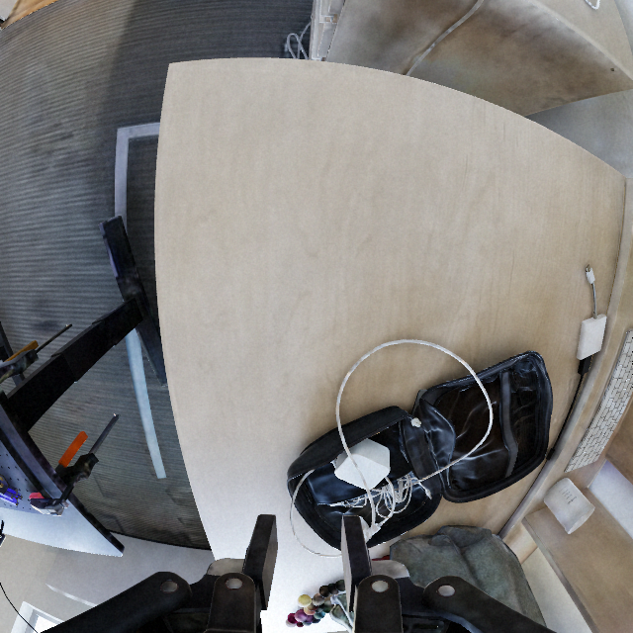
From where this photo was taken, how far away is the black video cable @ <585, 363>? (in centimeters)
Answer: 31.2
Distance of the coiled white cable @ <400, 497> from camera < 10 centimeters? True or false?
Answer: false
What's the straight distance from the spot at pixel <425, 363> over to the white adapter @ <592, 338>? (in centimeters)
Answer: 26.7
